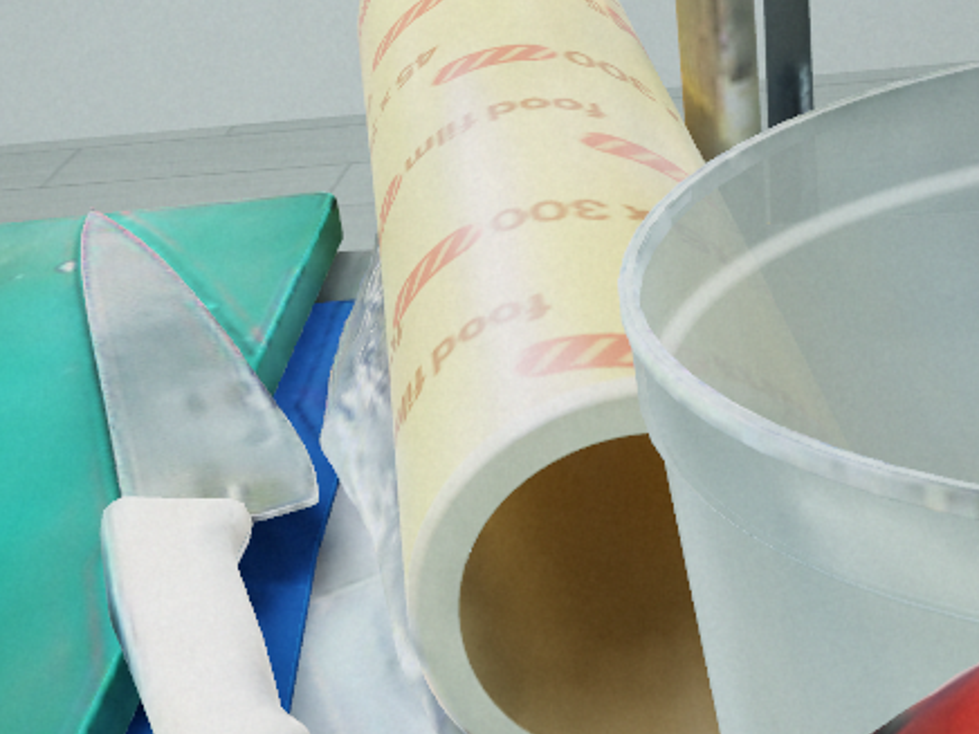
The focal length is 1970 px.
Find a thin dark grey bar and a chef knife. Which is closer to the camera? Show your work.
Thin dark grey bar: at (793, 50), depth ≈ 147.5 cm
Chef knife: at (203, 459), depth ≈ 56.8 cm
Compare the depths: 56.8 < 147.5
Closer: chef knife
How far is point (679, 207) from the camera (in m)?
0.333
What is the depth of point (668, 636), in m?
0.476
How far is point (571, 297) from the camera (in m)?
0.431
